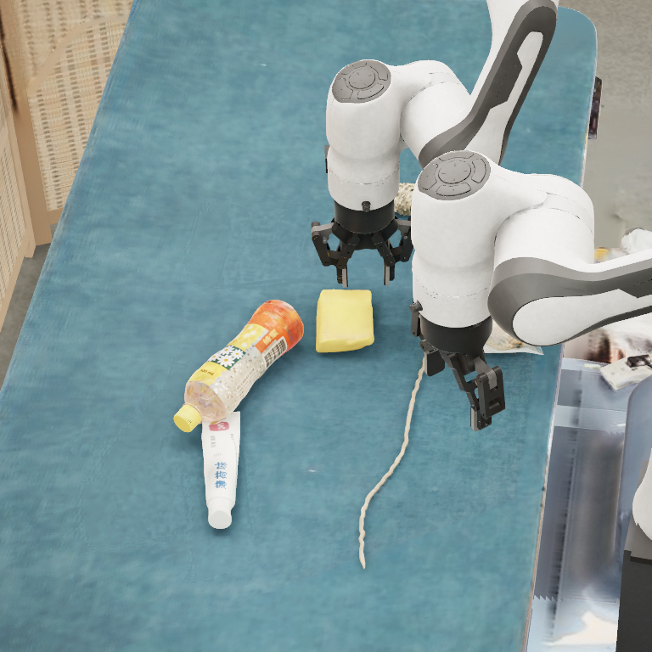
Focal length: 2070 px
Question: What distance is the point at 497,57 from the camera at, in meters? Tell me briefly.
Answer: The depth is 2.37 m.

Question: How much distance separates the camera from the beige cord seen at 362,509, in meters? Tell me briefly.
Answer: Roughly 2.51 m.

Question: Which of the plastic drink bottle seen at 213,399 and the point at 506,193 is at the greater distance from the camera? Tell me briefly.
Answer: the plastic drink bottle seen at 213,399

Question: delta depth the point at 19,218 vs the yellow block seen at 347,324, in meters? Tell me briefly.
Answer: Estimated 1.09 m.

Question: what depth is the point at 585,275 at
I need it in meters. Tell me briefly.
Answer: The point at 585,275 sits about 1.93 m away.

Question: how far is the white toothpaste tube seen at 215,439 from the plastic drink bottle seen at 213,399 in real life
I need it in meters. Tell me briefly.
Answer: Close to 0.05 m.

